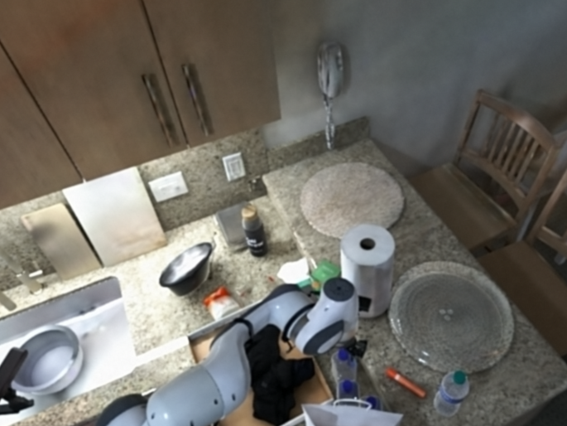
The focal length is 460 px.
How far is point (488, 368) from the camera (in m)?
1.28
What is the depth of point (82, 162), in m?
1.12
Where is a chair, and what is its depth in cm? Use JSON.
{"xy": [525, 273], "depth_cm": 184.5}
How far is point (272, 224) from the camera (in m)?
1.81
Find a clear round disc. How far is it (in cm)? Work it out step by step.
Pixel: (446, 309)
Edge pixels: (394, 295), (498, 347)
Size in the image = √((498 - 394)² + (347 - 295)²) = 116 px
True size ≈ 32.8 cm
Depth = focal length × true size / size in the image = 460 × 32.8 / 116 = 130.1 cm
